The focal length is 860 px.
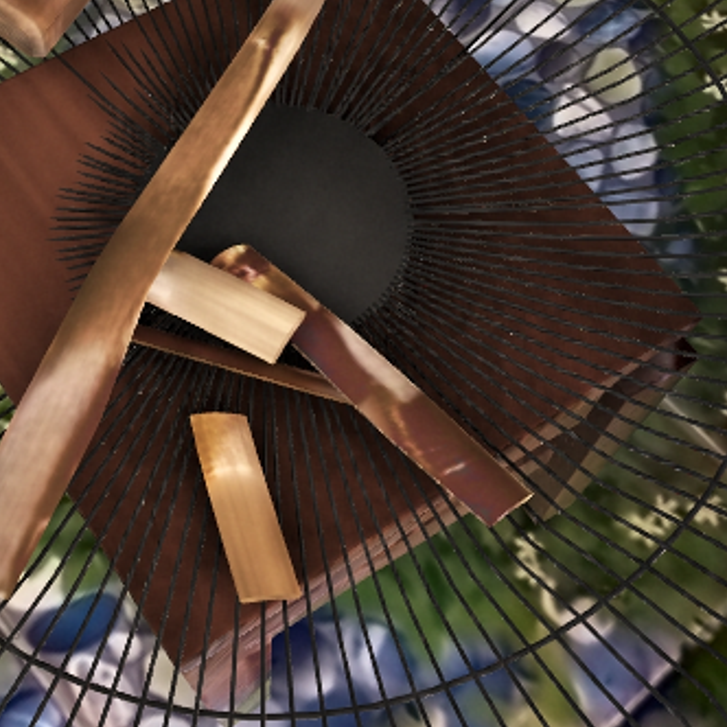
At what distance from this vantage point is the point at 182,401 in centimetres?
28.0

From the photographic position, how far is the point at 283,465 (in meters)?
0.279

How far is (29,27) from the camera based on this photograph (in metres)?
0.302

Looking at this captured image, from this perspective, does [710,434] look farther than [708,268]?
No

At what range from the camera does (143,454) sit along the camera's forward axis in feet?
0.894

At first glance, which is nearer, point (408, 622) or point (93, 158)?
point (93, 158)

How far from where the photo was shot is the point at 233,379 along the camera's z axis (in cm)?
28.4

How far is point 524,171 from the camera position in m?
0.332

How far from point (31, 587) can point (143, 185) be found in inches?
11.56

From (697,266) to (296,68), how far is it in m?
0.373

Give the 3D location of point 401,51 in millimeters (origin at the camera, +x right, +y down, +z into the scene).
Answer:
(14, -122, 348)

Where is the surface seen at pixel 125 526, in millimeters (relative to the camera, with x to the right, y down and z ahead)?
(-75, 52, 265)

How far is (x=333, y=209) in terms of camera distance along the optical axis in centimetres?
31.1

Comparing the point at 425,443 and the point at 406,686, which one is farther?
the point at 406,686

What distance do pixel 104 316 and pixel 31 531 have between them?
0.068 m

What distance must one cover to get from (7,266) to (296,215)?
10.3cm

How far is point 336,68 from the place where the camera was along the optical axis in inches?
13.47

